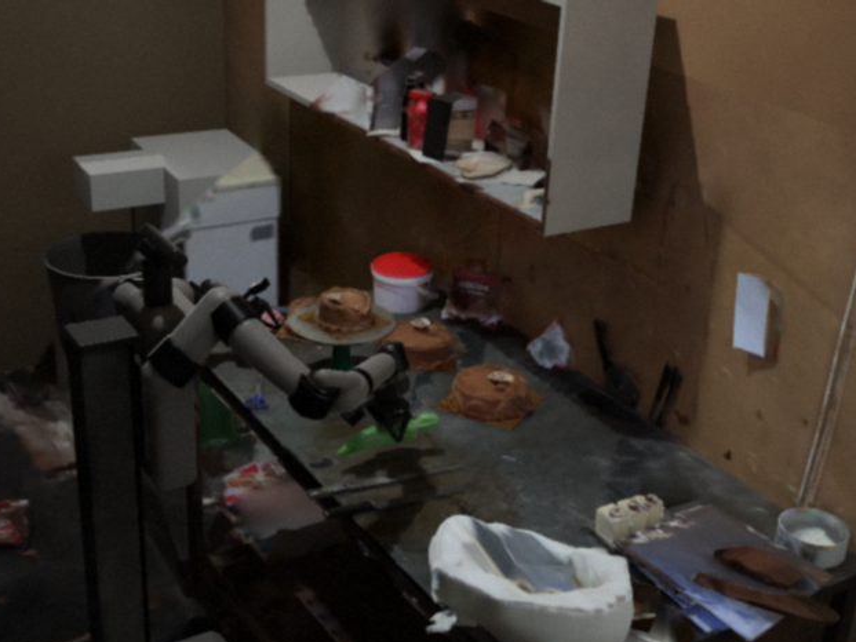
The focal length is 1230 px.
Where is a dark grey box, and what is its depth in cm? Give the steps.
Position in the image: (452, 109)
Edges: (445, 163), (454, 92)
Size in the image = sqrt((454 - 445)^2 + (163 - 92)^2) = 72 px
Physical size ≈ 18.8 cm
Depth = focal length * physical size / size in the image = 1230 * 18.8 / 72 = 321.2 cm
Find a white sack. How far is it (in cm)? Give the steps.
Position in the image: (552, 616)
Edges: (431, 573), (631, 622)
Size in the image = sqrt((631 - 431)^2 + (622 - 573)^2) = 206 px
Physical size ≈ 35.3 cm
Depth = focal length * physical size / size in the image = 1230 * 35.3 / 206 = 210.8 cm
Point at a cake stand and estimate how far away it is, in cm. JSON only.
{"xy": [338, 356], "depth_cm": 310.5}
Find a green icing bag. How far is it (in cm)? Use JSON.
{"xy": [365, 438], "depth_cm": 275.5}
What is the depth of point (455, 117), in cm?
317.2
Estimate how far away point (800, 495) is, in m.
2.67
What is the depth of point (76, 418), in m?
2.57
